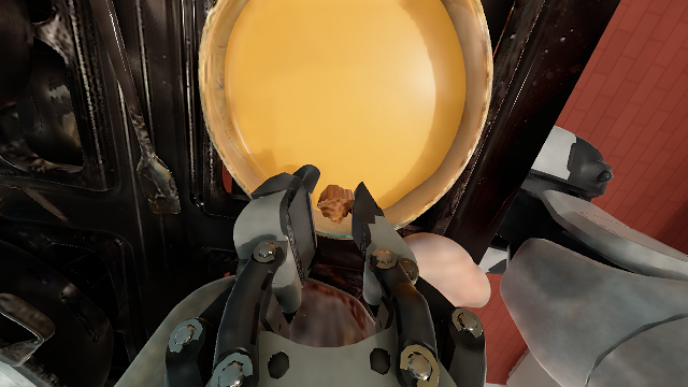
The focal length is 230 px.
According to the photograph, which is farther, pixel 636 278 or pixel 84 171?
pixel 636 278

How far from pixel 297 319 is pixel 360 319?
8.4 centimetres

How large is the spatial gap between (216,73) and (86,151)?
0.207 m

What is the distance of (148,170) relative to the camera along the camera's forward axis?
25.2cm

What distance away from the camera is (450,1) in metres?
0.149

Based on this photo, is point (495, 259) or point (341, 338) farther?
point (495, 259)

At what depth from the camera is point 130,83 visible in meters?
0.220

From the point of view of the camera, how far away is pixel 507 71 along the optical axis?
8.71 inches

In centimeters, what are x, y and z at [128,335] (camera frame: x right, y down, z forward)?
(-33.3, 22.0, 35.0)

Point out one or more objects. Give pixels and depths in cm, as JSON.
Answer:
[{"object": "spatula", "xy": [161, 183], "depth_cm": 25.8}]

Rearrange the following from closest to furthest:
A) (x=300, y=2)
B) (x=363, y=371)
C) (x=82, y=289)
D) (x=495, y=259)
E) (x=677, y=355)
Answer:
(x=363, y=371) → (x=300, y=2) → (x=677, y=355) → (x=82, y=289) → (x=495, y=259)

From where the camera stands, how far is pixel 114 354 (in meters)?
0.484

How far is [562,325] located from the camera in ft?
0.993

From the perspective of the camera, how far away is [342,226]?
0.193 meters

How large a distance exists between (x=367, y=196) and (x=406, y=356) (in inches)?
2.87

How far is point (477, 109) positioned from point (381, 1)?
101 millimetres

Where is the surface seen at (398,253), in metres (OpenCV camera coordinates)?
(0.022, 0.024, 0.093)

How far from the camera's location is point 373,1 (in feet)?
0.519
